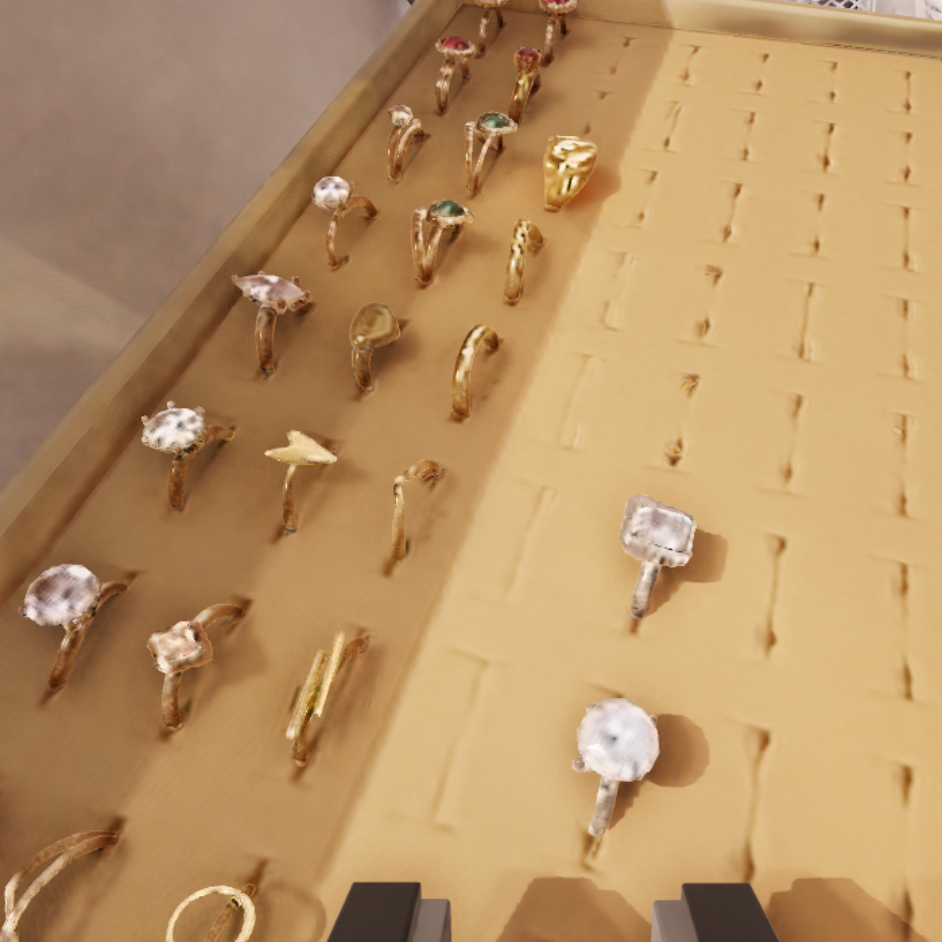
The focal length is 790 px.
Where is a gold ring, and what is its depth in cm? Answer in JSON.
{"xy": [438, 210], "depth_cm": 16.6}
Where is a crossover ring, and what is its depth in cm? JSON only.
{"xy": [86, 842], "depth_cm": 9.7}
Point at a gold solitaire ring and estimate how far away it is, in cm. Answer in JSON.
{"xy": [65, 588], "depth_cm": 10.9}
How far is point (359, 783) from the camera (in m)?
0.106
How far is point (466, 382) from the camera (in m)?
0.144
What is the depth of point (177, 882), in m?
0.099
